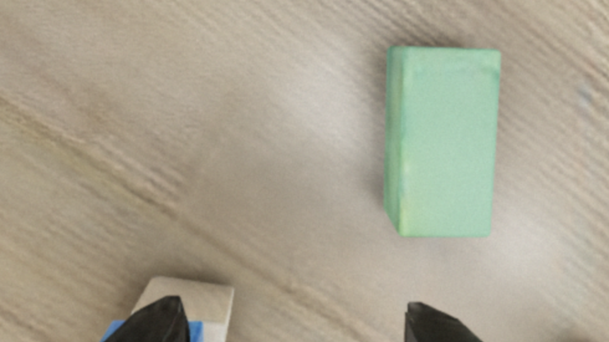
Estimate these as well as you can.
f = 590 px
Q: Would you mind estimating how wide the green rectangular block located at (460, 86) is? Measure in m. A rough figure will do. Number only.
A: 0.04
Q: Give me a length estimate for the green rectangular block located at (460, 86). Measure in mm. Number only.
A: 57
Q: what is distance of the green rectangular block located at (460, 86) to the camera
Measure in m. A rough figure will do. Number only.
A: 0.17
